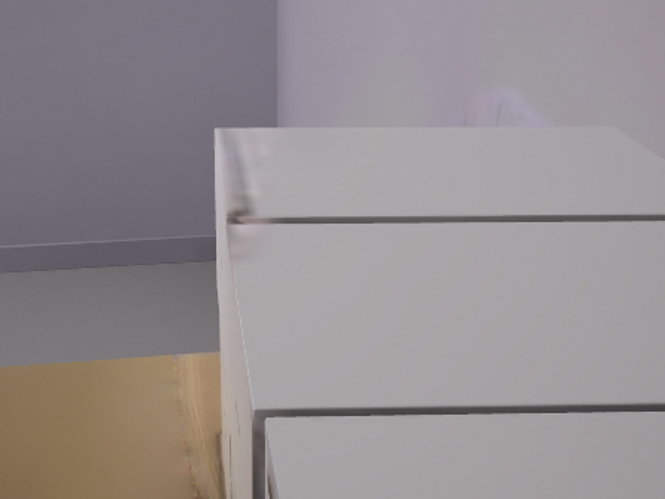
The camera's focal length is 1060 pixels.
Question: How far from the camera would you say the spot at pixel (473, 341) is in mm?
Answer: ~292 millimetres.

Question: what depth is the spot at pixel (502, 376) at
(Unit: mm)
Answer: ~274 millimetres.

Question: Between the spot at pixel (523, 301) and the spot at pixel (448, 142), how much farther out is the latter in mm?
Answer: ~159 millimetres.

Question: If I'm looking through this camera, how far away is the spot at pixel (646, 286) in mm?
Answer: ~330 millimetres.

